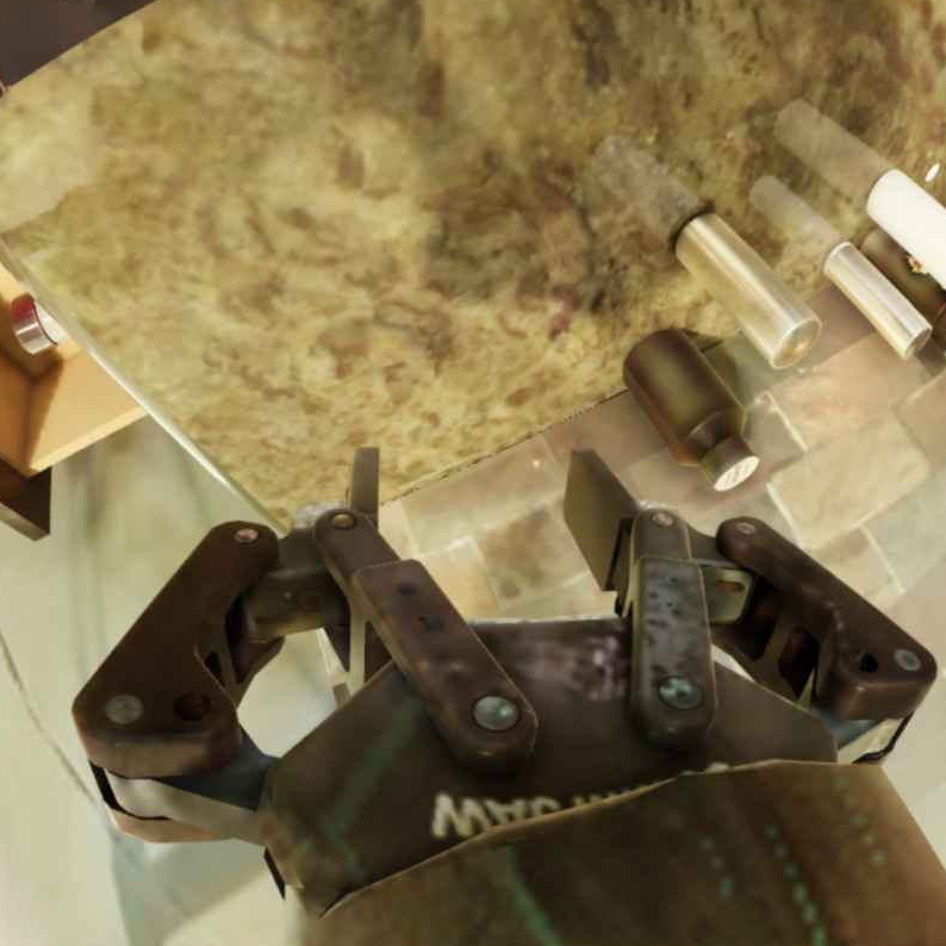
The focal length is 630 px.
**tool tip to the white spice shaker located at (928, 234), distance please
(in cm)**
32.0 centimetres

**Which horizontal and vertical shift centers the end effector on the silver spice shaker located at (901, 327) in cm?**
right 27.7 centimetres, then up 2.9 centimetres

**Find the offset of the shiny silver cylinder located at (702, 251) from the fingertip point, expressed in the gripper frame. (in cm)**
right 12.3 centimetres, then up 5.8 centimetres, then forward 11.3 centimetres

**How far is the dark brown bottle located at (680, 405) displaced sideways from the gripper fingers in cm?**
right 13.0 centimetres

